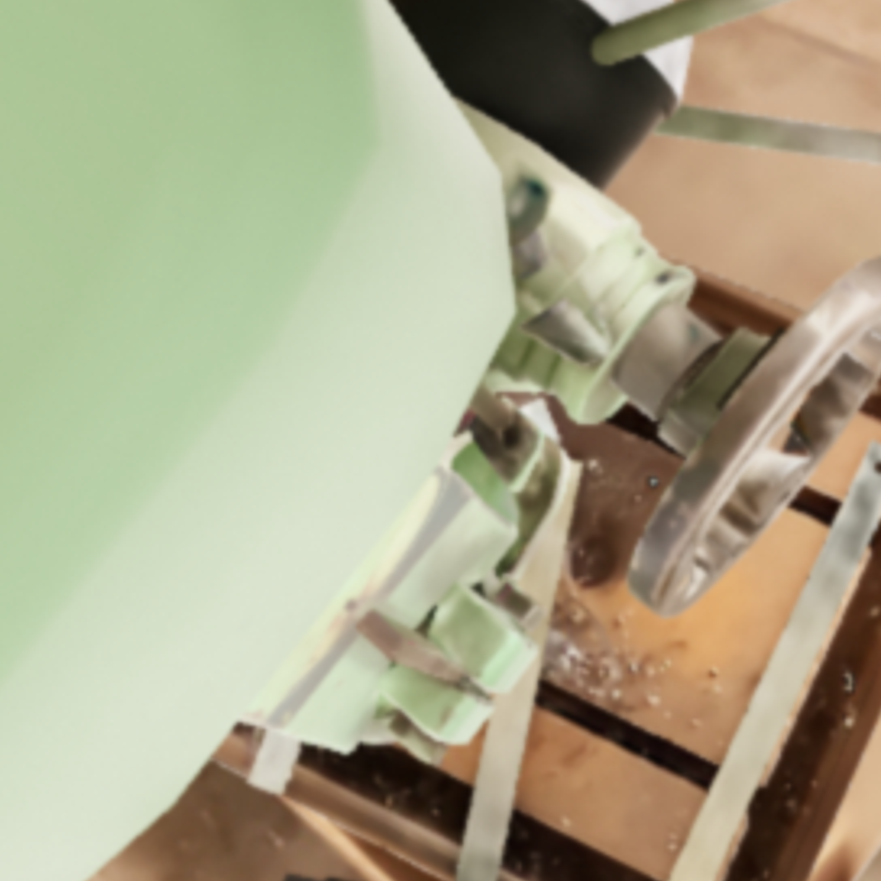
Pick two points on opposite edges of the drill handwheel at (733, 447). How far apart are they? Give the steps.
Actual span ≈ 12.9 cm
Endpoints: (628, 588), (877, 255)
Span in the image = √((877 - 628)² + (588 - 255)²) = 416 px
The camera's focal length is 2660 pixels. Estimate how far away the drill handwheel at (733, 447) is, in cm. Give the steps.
Distance = focal length · actual span / span in the image = 2660 · 12.9 / 416 = 82.5 cm
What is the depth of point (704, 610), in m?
1.321
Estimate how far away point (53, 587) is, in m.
0.457
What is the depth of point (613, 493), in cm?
134.0
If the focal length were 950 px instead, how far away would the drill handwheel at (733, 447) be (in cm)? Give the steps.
Distance = focal length · actual span / span in the image = 950 · 12.9 / 416 = 29.5 cm
